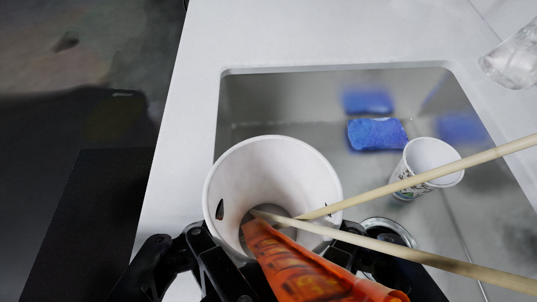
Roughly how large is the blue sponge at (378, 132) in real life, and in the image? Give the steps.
Physical size ≈ 12.2 cm
Edges: (348, 134), (405, 132)
Size in pixels = √((405 - 348)² + (134 - 132)²) = 57 px
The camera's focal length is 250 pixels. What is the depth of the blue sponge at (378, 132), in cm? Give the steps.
Distance = focal length · physical size / size in pixels = 250 · 12.2 / 57 = 53.5 cm
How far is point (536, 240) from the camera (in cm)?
31.2
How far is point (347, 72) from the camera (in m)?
0.444
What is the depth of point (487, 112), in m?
0.369
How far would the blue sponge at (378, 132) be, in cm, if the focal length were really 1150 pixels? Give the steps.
Distance = focal length · physical size / size in pixels = 1150 · 12.2 / 57 = 246.1 cm
